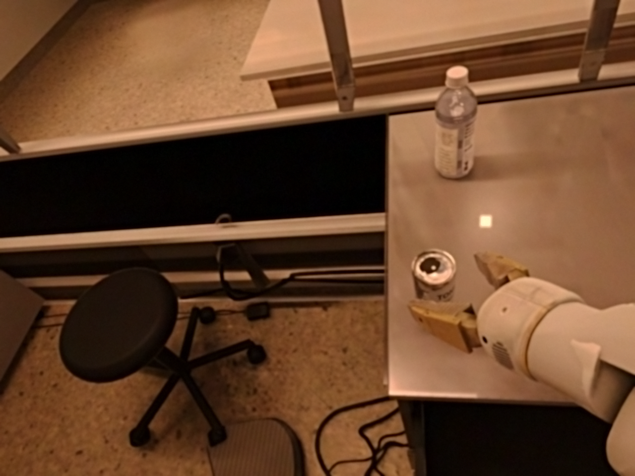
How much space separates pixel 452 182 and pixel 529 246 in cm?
18.1

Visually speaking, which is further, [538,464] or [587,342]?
[538,464]

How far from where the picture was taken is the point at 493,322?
1.270 ft

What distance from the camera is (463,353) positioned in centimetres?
57.4

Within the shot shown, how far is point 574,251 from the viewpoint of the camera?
24.74 inches

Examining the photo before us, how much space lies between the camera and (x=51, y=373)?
5.607ft

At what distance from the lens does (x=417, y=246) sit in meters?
0.696

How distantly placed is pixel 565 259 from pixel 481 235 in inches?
4.81

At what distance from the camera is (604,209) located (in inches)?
25.94

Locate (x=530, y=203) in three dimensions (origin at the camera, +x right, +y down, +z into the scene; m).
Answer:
(0.355, -0.057, 0.698)

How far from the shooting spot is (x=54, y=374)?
5.587ft

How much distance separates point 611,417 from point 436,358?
270 mm

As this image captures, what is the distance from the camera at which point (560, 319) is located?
346 mm

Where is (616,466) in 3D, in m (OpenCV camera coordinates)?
(0.205, 0.157, 0.286)

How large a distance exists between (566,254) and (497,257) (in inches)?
8.45

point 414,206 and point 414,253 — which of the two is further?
point 414,206

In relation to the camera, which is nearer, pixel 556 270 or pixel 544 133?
pixel 556 270
